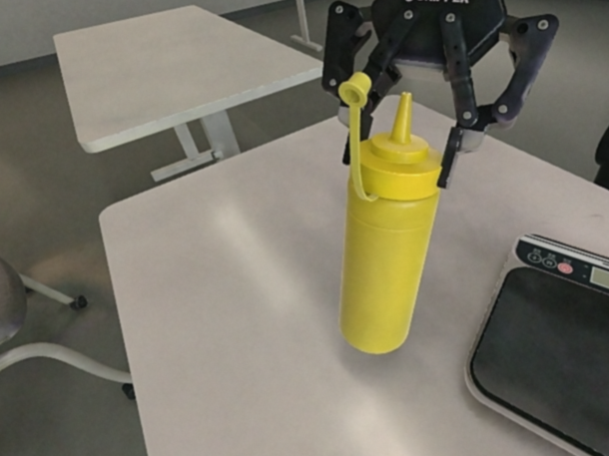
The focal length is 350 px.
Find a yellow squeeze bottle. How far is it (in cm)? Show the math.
Location: (390, 268)
Edges: (342, 263), (422, 273)
Size in pixels = sqrt((422 - 342)^2 + (273 - 263)^2) = 81 px
Real size ≈ 6.0 cm
Depth = focal length * real size / size in pixels = 350 * 6.0 / 81 = 25.9 cm
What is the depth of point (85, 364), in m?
0.891
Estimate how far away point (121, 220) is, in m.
0.523
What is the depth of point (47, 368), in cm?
116.9
